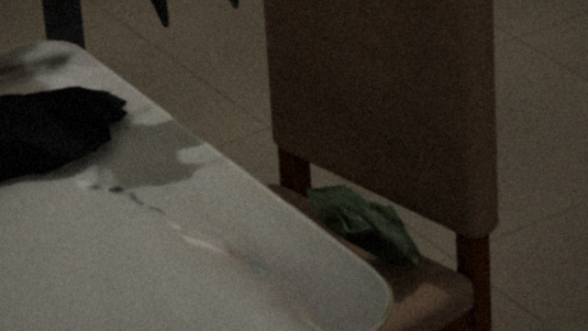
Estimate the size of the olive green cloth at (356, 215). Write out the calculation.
True size ~ 19.2 cm
Edge pixels: (306, 188), (419, 250)
Size in pixels = sqrt((419 - 306)**2 + (250 - 188)**2) = 129 px
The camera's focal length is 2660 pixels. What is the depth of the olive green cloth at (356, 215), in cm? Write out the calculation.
Distance = focal length * true size / size in pixels = 2660 * 19.2 / 129 = 395.9 cm
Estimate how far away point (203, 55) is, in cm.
544.7
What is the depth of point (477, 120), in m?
3.639
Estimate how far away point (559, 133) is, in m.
5.064
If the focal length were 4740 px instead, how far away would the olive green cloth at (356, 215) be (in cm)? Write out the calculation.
Distance = focal length * true size / size in pixels = 4740 * 19.2 / 129 = 705.5 cm
